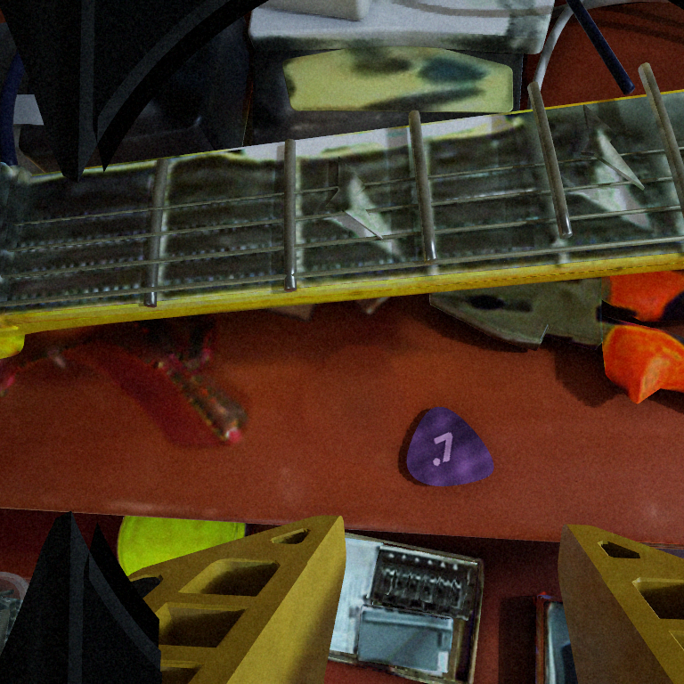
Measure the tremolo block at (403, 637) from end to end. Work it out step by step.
Actual span ≈ 6.8 cm
Edges: (359, 631), (451, 644)
Apparent span = √((451 - 359)² + (644 - 631)²) = 93 px
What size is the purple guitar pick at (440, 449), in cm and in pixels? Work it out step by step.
Actual span ≈ 2.3 cm
Edges: (417, 427), (472, 481)
Apparent span = √((472 - 417)² + (481 - 427)²) = 77 px
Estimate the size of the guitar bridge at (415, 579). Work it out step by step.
Actual span ≈ 7.7 cm
Edges: (373, 571), (472, 591)
Apparent span = √((472 - 373)² + (591 - 571)²) = 101 px
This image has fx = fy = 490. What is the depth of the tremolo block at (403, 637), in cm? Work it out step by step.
Distance from the camera = focal length · actual span / apparent span = 490 · 6.8 / 93 = 35.8 cm
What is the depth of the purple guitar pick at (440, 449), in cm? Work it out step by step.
Distance from the camera = focal length · actual span / apparent span = 490 · 2.3 / 77 = 14.6 cm
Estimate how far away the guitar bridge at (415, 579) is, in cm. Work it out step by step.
Distance from the camera = focal length · actual span / apparent span = 490 · 7.7 / 101 = 37.4 cm
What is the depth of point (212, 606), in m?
0.066
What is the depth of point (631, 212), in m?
0.111
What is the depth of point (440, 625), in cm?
35.8
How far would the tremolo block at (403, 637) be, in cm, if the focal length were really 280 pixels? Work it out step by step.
Distance from the camera = focal length · actual span / apparent span = 280 · 6.8 / 93 = 20.5 cm
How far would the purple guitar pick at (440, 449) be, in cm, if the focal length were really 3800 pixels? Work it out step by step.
Distance from the camera = focal length · actual span / apparent span = 3800 · 2.3 / 77 = 113.5 cm
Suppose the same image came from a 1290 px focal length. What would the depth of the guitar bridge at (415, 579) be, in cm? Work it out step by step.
Distance from the camera = focal length · actual span / apparent span = 1290 · 7.7 / 101 = 98.3 cm
